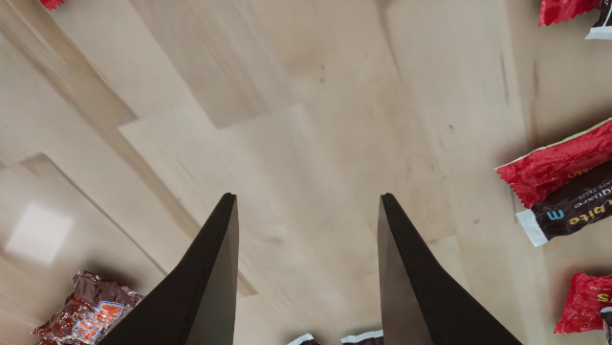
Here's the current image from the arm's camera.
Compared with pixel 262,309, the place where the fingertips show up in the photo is higher.
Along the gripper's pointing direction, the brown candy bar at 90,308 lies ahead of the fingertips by 14.6 centimetres.
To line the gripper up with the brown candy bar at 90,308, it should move 13.9 centimetres left and 16.2 centimetres down.
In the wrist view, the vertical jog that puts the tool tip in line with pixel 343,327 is 20.8 centimetres down.
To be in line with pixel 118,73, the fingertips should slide 8.4 centimetres left.
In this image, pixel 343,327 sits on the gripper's right.
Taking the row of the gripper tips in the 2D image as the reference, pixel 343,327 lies below it.
